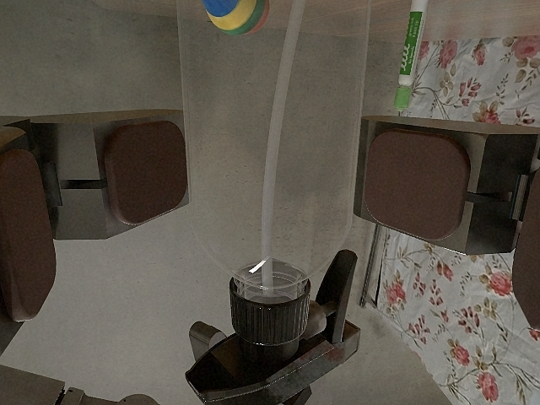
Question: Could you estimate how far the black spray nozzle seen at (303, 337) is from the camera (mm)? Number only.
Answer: 161

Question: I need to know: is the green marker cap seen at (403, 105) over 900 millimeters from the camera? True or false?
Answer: False.

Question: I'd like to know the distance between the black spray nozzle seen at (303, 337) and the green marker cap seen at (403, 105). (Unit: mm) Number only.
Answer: 344

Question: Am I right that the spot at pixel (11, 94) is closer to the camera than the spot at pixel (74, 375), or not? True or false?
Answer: True.

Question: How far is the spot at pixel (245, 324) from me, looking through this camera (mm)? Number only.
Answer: 141

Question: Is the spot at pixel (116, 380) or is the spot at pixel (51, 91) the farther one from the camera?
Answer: spot at pixel (116, 380)

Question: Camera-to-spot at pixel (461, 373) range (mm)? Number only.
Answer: 872

